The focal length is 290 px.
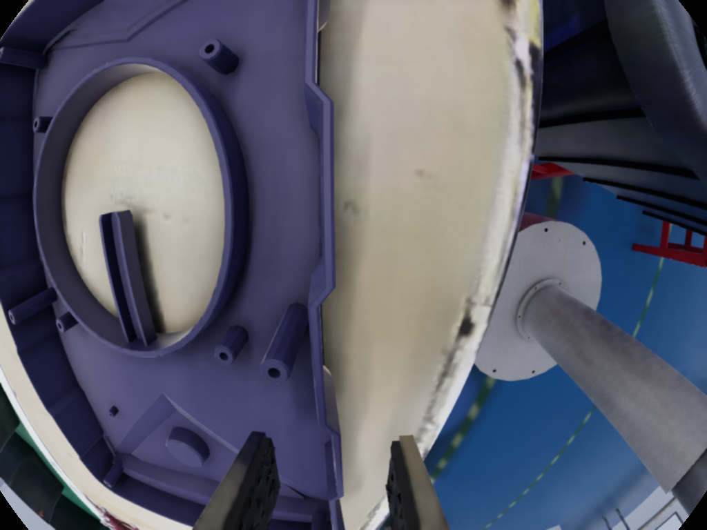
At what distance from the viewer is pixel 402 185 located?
0.08 metres

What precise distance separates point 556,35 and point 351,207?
244 mm

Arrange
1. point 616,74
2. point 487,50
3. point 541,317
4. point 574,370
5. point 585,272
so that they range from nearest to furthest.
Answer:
1. point 487,50
2. point 616,74
3. point 574,370
4. point 541,317
5. point 585,272

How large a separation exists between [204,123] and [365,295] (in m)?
0.08

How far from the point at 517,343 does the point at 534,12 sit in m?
0.85

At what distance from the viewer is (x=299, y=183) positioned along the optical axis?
0.255 ft

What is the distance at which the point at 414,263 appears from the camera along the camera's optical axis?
0.09 m

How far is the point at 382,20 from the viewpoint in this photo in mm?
68

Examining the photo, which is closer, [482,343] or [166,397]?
[166,397]

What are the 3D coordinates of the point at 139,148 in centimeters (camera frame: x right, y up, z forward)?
(-7.7, 4.2, 7.9)

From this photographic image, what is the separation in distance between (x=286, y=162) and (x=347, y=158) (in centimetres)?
1.8

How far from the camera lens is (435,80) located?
0.242 ft

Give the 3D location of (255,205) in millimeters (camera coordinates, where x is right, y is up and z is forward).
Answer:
(-28, 17, 79)

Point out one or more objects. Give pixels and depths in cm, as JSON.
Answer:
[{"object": "red stool", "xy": [663, 250], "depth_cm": 73.4}]

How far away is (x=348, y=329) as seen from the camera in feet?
0.32

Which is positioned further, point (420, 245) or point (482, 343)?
point (482, 343)

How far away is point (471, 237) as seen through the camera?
0.289 ft

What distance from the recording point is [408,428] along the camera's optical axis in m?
0.11
